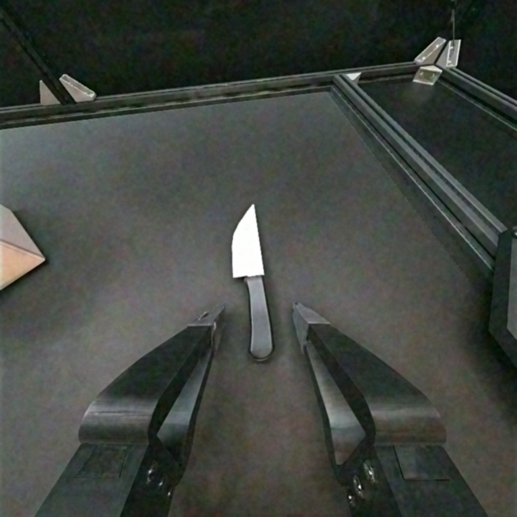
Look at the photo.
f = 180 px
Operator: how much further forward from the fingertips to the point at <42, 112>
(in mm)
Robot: 249
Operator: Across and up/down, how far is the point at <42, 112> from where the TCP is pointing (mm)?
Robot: left: 327, then up: 152
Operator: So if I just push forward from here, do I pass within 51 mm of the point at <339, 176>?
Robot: no
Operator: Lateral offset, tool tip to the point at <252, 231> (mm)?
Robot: left: 6
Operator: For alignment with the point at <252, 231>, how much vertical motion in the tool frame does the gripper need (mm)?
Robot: up: 33
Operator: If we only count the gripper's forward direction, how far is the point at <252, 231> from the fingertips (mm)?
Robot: 59
